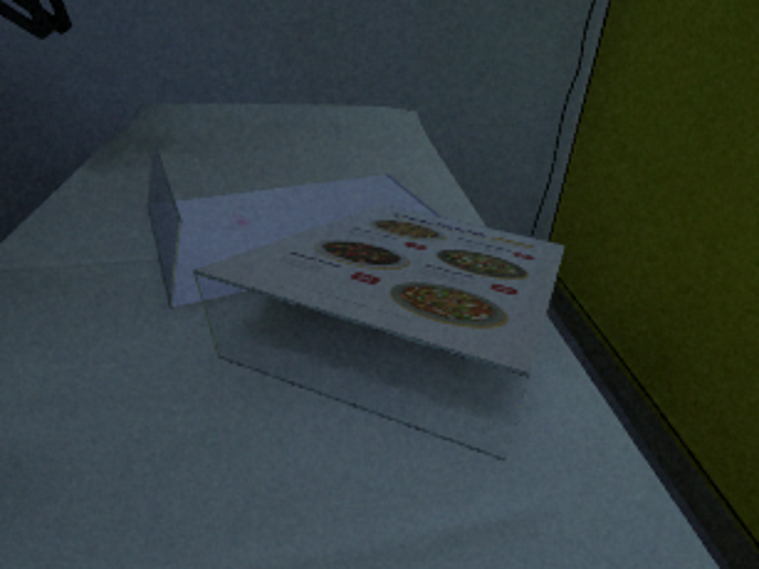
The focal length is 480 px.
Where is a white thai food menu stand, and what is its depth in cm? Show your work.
Location: (461, 325)
Opposite edges: (211, 264), (536, 353)
Apparent size = sqrt((536 - 211)**2 + (353 - 264)**2) = 337 px
Physical size ~ 20.7 cm
Depth = focal length * physical size / apparent size = 480 * 20.7 / 337 = 29.5 cm
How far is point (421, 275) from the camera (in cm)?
34.7
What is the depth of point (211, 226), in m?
0.498
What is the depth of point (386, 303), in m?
0.292
